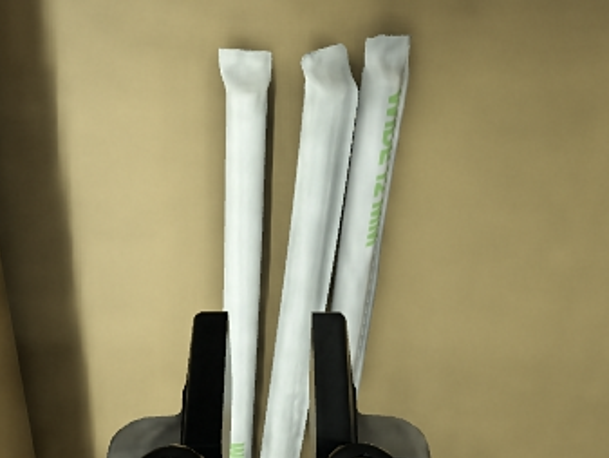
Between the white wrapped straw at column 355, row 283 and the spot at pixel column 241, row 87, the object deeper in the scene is the white wrapped straw at column 355, row 283.
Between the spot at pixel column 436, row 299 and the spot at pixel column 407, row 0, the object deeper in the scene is the spot at pixel column 436, row 299.
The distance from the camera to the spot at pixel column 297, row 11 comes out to 22.1 cm.
